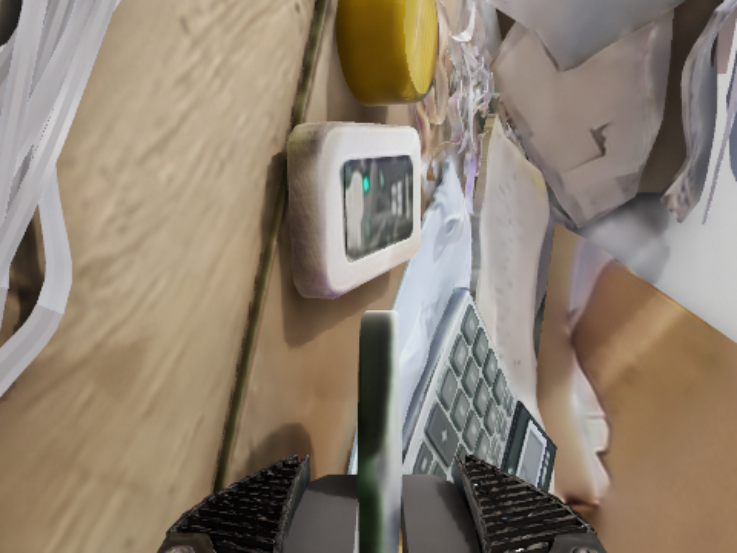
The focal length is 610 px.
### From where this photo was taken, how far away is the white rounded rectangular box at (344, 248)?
8.7 inches

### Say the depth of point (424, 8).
9.8 inches

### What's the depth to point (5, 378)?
4.7 inches

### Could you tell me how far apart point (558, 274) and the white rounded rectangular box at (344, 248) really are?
16.5 inches

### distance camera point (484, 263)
16.6 inches

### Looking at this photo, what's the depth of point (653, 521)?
19.2 inches

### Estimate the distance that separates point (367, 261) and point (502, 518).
5.1 inches

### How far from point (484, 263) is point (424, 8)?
8.1 inches

